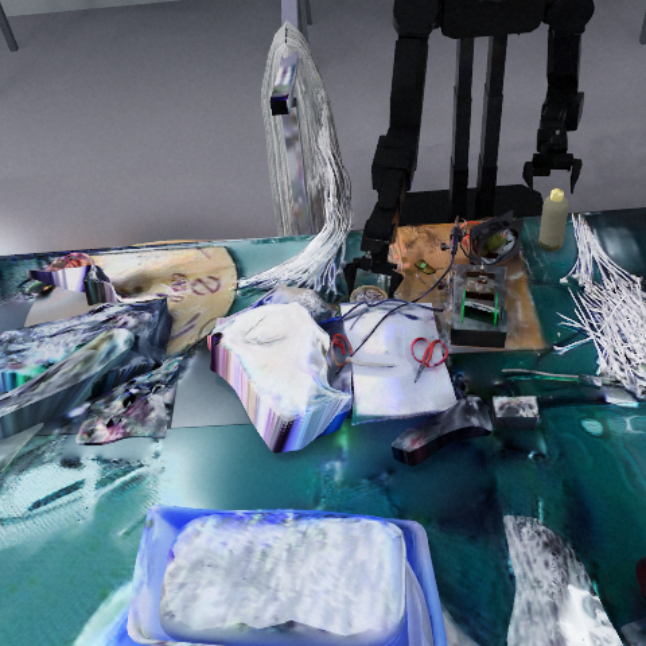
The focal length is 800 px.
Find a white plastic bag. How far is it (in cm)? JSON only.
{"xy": [281, 384], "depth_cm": 170.9}
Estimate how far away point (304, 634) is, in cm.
131.2
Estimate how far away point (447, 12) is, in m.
2.085
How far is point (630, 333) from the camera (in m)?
1.832
